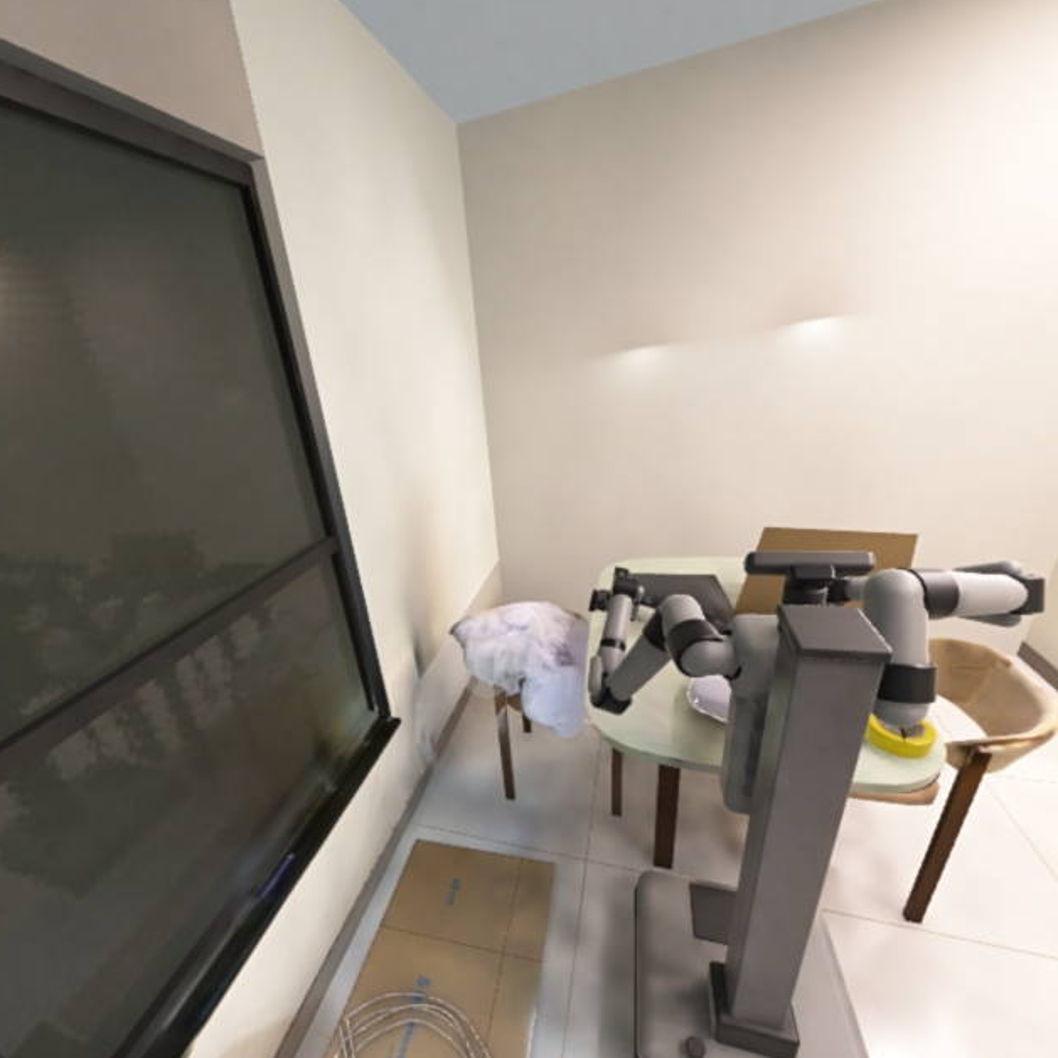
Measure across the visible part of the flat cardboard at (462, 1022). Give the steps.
Real span ~ 52.1 cm
Opposite edges: (356, 978), (530, 1050)
Apparent span = sqrt((530 - 356)**2 + (1050 - 978)**2) = 188 px
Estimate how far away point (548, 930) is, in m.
1.53
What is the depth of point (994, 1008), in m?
1.24
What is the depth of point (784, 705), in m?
0.75
